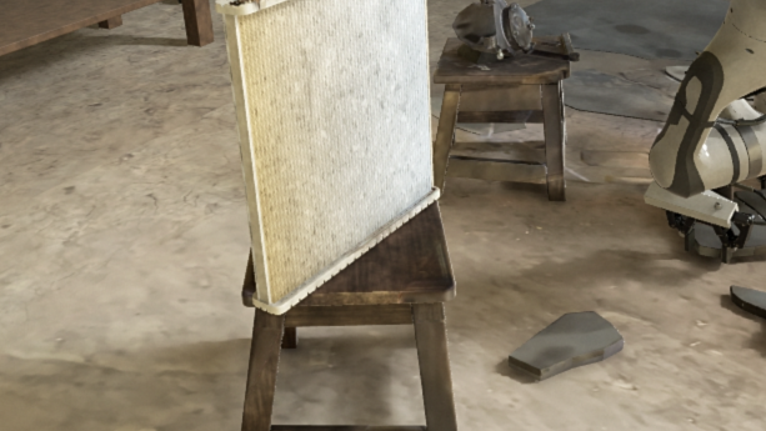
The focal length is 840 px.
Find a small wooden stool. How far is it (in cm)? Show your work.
Location: (411, 295)
Endpoints: (252, 329), (446, 329)
Apparent size = 446 - 252 = 194 px
Real size ~ 24.6 cm
Distance from the camera = focal length * real size / apparent size = 840 * 24.6 / 194 = 106.5 cm
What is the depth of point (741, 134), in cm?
121.8
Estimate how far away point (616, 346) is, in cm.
126.5
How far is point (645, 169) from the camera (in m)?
1.793
